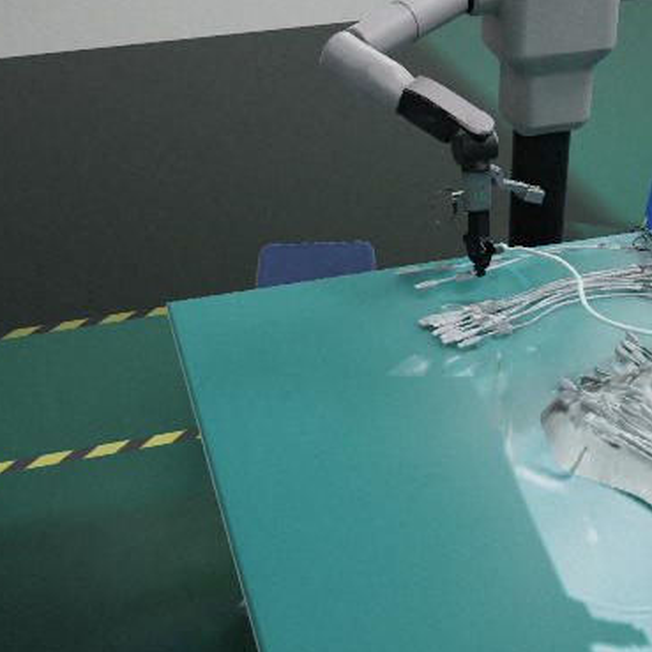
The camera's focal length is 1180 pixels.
Prompt: From this vantage point, how far off is pixel (525, 22) in feet?
Response: 7.9 ft.

Prompt: How far is pixel (499, 45) from where the picture was taken in feet?
Response: 8.1 ft.

Prompt: Which object has the greater depth, pixel (428, 16) or pixel (515, 241)?
Response: Pixel (515, 241).

